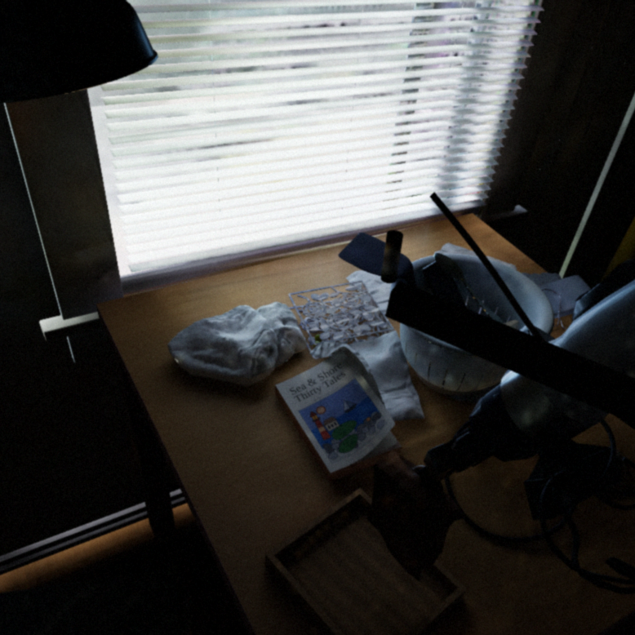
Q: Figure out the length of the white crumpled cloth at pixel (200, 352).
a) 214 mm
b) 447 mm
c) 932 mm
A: a)
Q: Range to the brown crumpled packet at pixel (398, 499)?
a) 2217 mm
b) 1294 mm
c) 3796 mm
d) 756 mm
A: d)
